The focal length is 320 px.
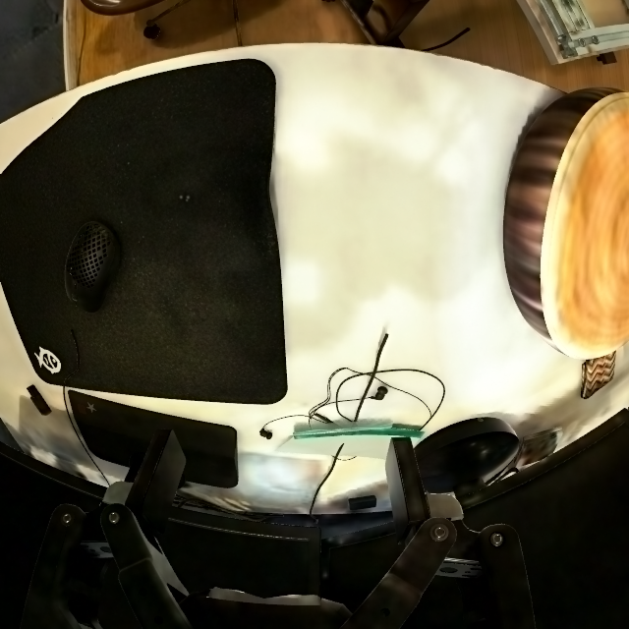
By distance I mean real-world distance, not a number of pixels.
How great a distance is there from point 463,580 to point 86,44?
151.2 cm

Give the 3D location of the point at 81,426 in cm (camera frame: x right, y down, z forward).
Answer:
(-41.3, 19.8, 44.5)

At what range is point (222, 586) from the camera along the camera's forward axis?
0.888 feet

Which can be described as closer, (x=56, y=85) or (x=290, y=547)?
(x=290, y=547)

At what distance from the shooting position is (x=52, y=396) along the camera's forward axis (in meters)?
0.436

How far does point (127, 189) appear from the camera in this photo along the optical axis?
284 millimetres

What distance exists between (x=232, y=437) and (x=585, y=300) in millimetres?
492

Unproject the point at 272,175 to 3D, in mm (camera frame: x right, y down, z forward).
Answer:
(-40, -133, 288)

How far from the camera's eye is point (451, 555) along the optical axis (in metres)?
0.071

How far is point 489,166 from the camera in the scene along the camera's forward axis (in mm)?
277

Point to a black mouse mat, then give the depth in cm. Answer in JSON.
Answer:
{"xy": [178, 266], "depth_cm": 32.7}

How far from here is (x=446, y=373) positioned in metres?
0.400

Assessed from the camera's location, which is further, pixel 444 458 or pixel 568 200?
pixel 444 458

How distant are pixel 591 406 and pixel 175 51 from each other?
1467 mm

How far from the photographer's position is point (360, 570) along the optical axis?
1.250 ft

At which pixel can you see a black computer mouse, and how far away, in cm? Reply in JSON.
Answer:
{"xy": [100, 247], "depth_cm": 29.0}

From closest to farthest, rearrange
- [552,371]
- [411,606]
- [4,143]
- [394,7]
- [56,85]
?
[411,606] → [4,143] → [552,371] → [394,7] → [56,85]

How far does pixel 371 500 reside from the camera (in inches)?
20.76

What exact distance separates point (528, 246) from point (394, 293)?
0.152m
